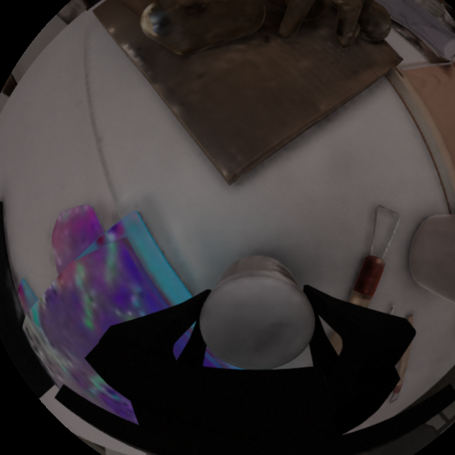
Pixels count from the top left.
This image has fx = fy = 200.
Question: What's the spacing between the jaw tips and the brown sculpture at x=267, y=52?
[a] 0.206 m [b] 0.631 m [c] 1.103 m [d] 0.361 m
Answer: a

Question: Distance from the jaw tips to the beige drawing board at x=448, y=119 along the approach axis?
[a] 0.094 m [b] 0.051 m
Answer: a

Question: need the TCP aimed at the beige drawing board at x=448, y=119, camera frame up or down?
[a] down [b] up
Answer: b

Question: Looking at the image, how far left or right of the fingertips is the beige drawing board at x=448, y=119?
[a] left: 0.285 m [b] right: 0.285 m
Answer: b

